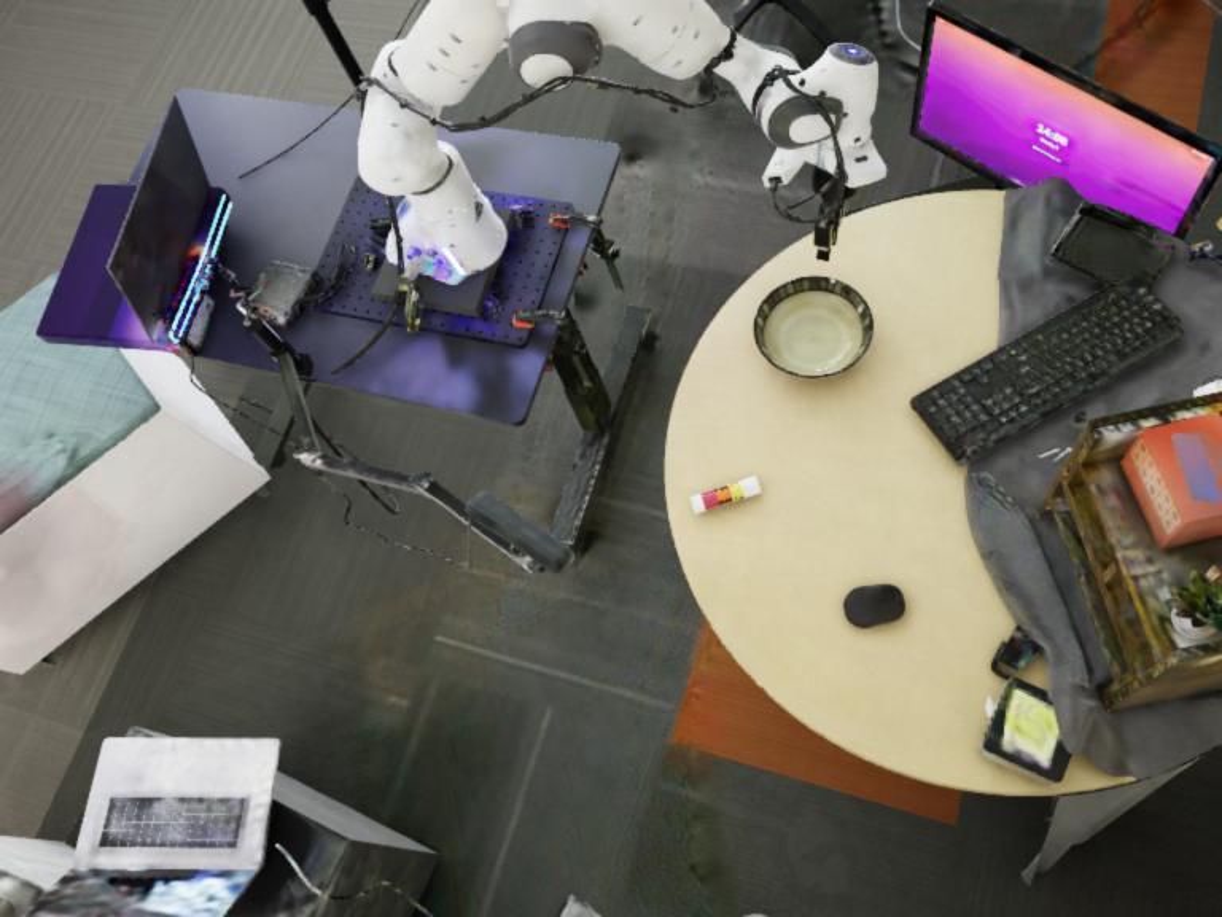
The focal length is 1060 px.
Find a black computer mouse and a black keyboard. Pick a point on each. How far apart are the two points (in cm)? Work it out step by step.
Black computer mouse: at (880, 599), depth ≈ 162.3 cm
Black keyboard: at (1025, 392), depth ≈ 172.0 cm
Difference across the image ≈ 41.6 cm
Depth difference = 172.0 - 162.3 = 9.7 cm
Total distance = √(difference across the image² + depth difference²) = √(41.6² + 9.7²) = 42.7 cm
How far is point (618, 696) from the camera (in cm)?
239.7
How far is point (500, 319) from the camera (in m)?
1.88
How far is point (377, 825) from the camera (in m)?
2.31
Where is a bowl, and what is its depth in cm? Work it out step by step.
Pixel: (840, 330)
Edge pixels: (753, 327), (873, 327)
Size in pixels = 873 - 753 = 120 px
Actual size ≈ 20.2 cm
Depth = focal length · actual size / size in pixels = 1060 · 20.2 / 120 = 178.4 cm
